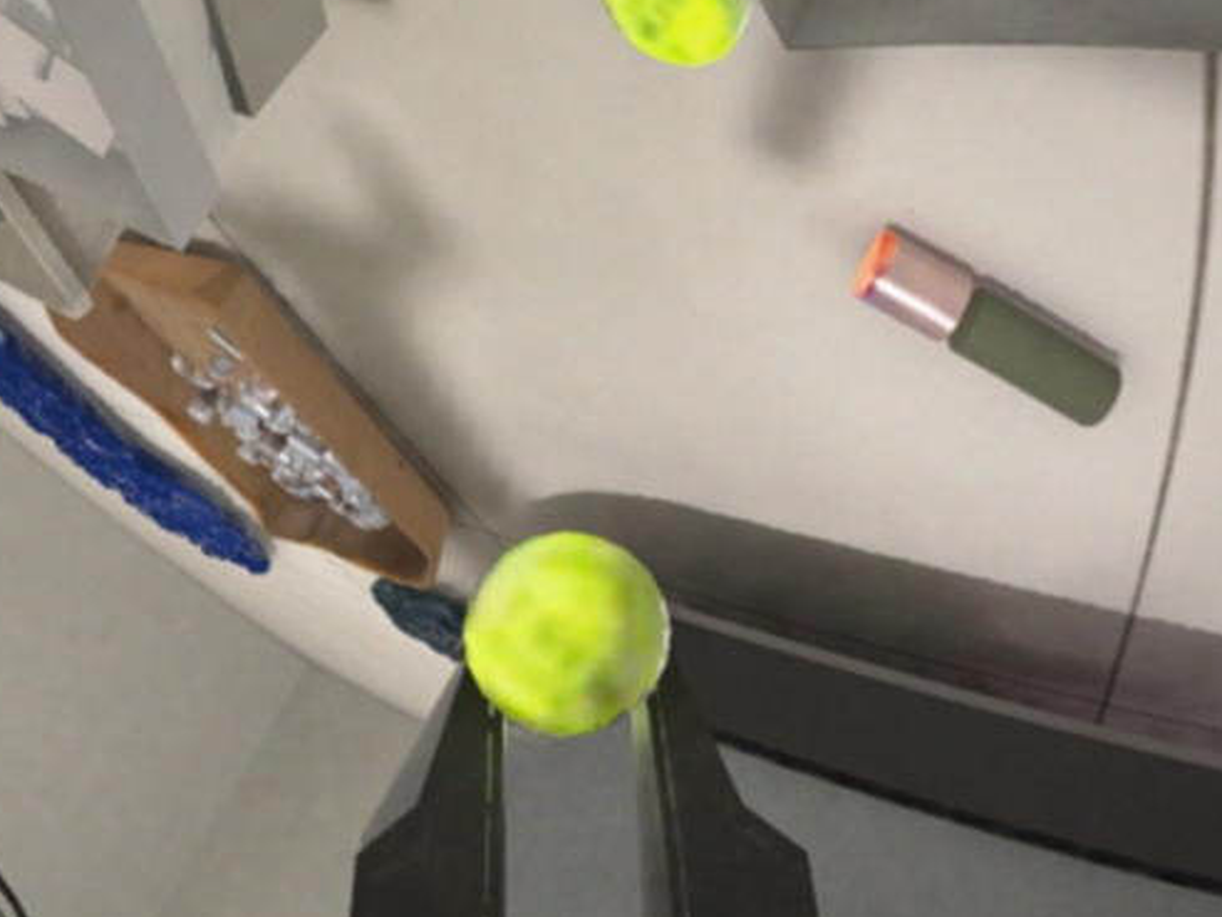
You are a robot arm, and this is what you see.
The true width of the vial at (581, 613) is 1.9 cm.
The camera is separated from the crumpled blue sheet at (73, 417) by 96.8 cm.
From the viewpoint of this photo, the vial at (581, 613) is 8.7 cm away.
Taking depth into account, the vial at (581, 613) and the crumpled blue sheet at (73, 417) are 101.3 cm apart.
